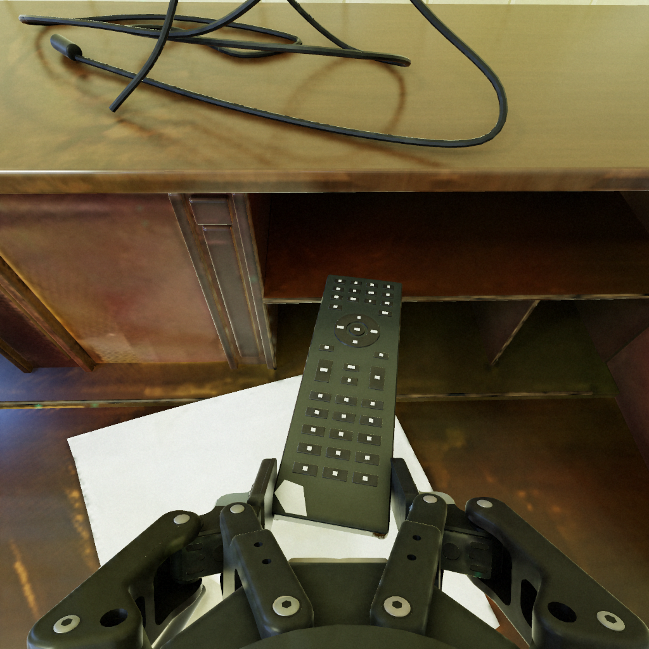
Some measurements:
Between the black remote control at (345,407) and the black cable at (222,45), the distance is twenty-three centimetres.
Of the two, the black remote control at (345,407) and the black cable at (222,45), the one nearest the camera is the black remote control.
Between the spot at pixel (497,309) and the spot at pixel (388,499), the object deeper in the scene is the spot at pixel (497,309).
